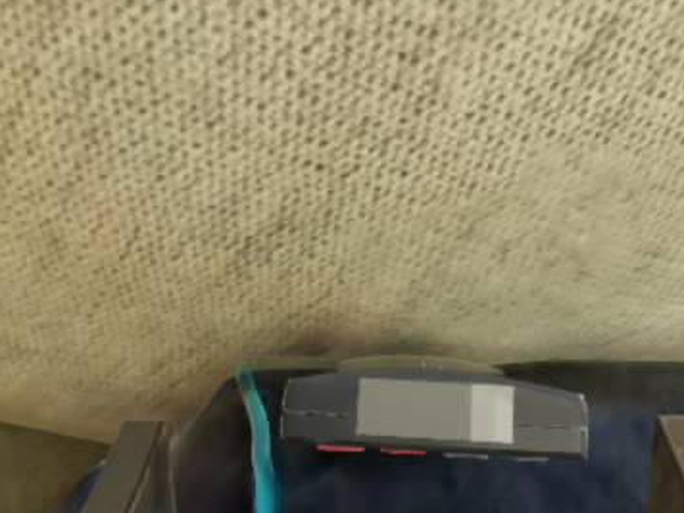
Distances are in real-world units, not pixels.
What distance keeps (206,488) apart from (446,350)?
82mm

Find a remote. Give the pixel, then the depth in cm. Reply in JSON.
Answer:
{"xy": [400, 398], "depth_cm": 14.8}

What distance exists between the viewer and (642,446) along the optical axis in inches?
10.25

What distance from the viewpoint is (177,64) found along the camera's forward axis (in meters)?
0.189

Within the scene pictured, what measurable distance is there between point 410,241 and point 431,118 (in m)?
0.043

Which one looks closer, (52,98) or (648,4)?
(648,4)

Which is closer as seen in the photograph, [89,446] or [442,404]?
[442,404]

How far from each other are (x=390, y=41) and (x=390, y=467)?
11.3 cm

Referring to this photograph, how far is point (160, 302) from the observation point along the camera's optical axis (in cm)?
26.7

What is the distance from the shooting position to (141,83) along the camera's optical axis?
194 millimetres

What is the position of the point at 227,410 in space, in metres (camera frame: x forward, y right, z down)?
(0.288, -0.034, 0.045)

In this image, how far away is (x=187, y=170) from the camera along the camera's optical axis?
21.5 centimetres

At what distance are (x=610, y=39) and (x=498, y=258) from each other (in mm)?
71

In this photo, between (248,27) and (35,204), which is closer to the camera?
(248,27)

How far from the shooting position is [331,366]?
0.997ft

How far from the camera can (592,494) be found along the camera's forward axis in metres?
0.249

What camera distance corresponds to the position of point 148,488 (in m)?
0.157

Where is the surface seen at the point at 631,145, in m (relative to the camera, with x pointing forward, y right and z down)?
(0.206, 0.064, -0.025)
